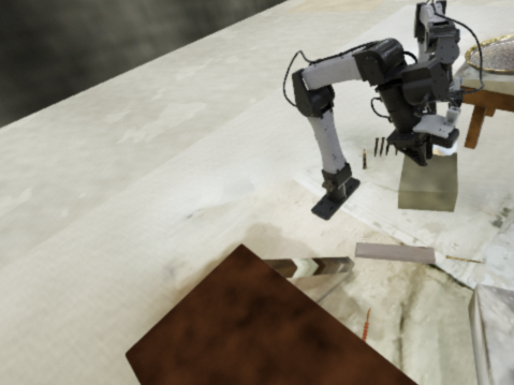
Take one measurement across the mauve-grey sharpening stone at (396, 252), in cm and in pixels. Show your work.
True size ≈ 20.5 cm
Opposite edges: (355, 250), (434, 255)
Apparent size = √((434 − 355)² + (255 − 250)²) = 79 px
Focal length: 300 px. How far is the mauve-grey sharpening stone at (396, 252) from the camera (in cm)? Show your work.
Distance from the camera = focal length × true size ÷ apparent size = 300 × 20.5 ÷ 79 = 77.8 cm
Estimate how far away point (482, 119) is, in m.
1.017
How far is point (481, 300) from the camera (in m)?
0.601
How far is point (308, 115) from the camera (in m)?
0.787
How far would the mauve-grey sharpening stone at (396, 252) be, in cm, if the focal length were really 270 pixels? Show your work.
Distance from the camera = focal length × true size ÷ apparent size = 270 × 20.5 ÷ 79 = 70.1 cm
